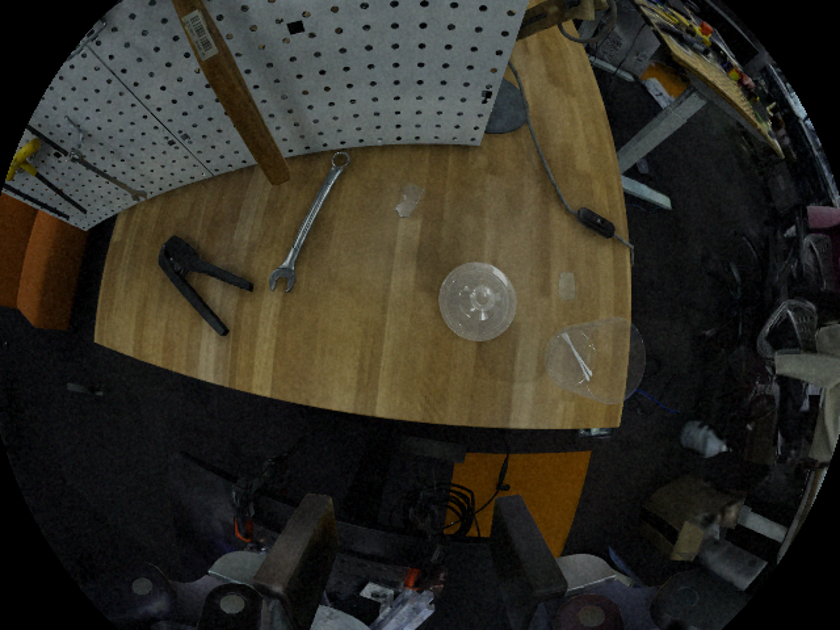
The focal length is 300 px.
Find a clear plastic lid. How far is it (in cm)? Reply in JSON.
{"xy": [490, 310], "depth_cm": 32.9}
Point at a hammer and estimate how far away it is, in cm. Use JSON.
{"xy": [242, 113], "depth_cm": 19.4}
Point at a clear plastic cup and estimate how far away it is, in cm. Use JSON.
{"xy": [608, 349], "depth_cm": 32.0}
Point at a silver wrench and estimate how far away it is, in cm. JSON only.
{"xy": [335, 172], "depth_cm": 35.7}
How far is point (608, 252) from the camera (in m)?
0.367
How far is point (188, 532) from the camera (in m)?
0.304
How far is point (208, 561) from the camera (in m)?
0.300
